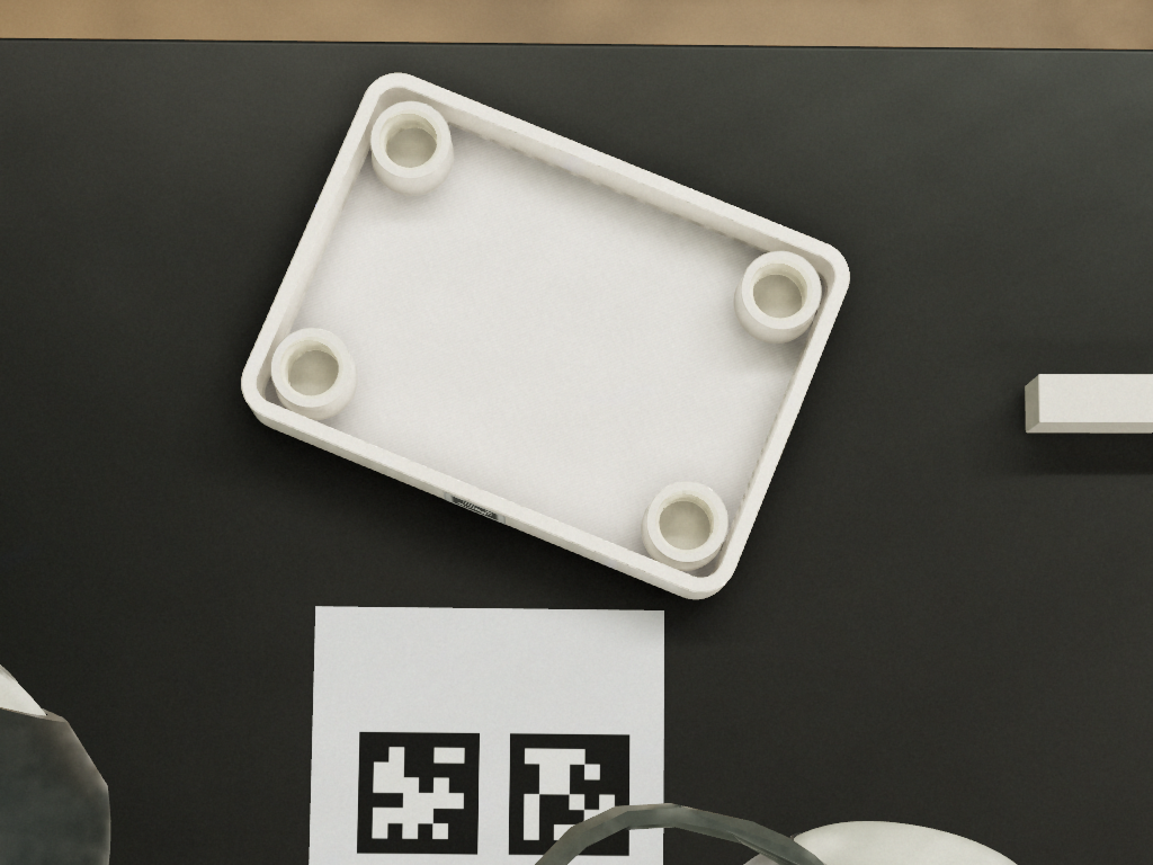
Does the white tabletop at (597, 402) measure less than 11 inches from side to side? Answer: yes
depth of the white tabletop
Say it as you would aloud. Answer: forty-one inches
